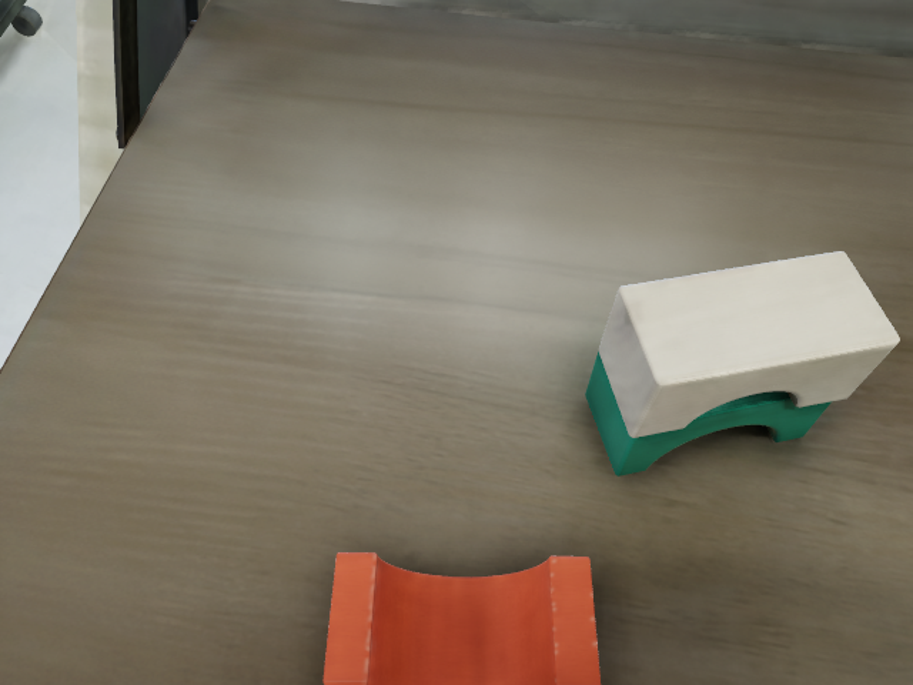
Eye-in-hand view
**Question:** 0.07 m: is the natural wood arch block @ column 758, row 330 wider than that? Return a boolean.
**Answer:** False

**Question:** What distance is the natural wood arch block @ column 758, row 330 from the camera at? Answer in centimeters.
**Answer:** About 18.3 cm.

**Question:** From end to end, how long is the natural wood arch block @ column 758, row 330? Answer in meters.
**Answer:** About 0.068 m.

